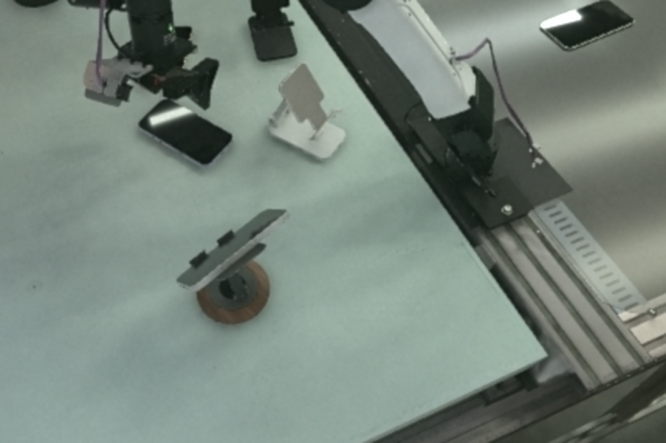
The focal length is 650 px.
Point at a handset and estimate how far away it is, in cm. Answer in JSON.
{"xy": [581, 30], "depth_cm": 106.5}
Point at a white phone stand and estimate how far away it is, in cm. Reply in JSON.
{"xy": [307, 124], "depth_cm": 98.3}
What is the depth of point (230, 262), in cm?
72.2
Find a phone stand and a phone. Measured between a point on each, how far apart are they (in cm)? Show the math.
Phone stand: pixel (245, 276), depth ≈ 83.0 cm
Phone: pixel (265, 223), depth ≈ 76.0 cm
Gap in the image plane ≈ 7.9 cm
Depth gap = 83.0 - 76.0 = 7.0 cm
Straight-line distance = sqrt(gap in the image plane^2 + depth gap^2) = sqrt(7.9^2 + 7.0^2) = 10.6 cm
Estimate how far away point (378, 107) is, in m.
1.004
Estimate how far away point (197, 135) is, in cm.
98.1
